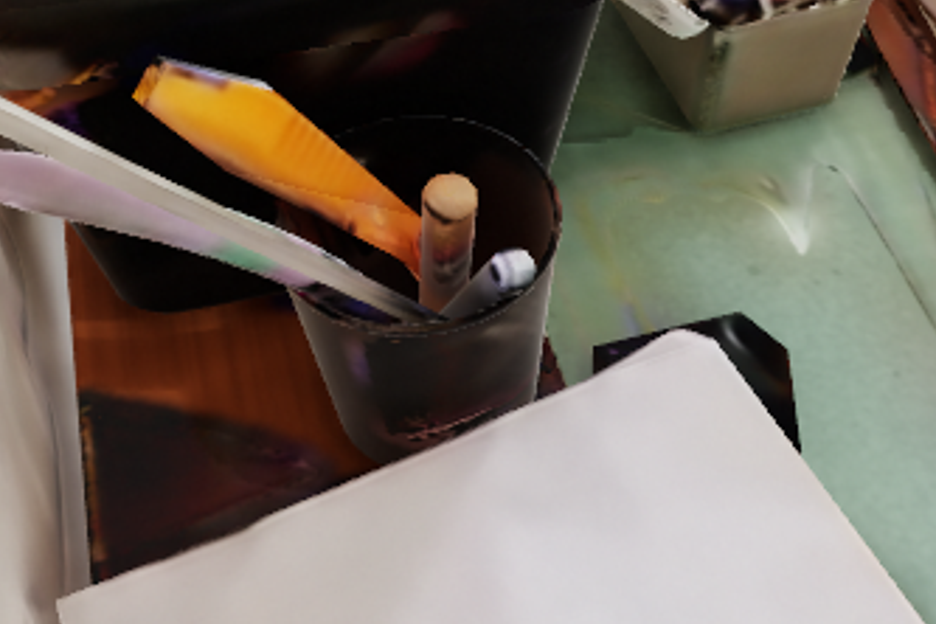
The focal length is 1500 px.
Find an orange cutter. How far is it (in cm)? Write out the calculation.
Location: (200, 108)
Endpoints: (269, 193), (314, 125)
Apparent size = sqrt((314 - 269)**2 + (193 - 125)**2) = 82 px
Actual size ~ 2.3 cm
Depth = focal length * actual size / apparent size = 1500 * 2.3 / 82 = 42.1 cm
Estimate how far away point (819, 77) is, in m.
0.595
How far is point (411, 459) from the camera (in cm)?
44.3
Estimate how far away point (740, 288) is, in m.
0.549
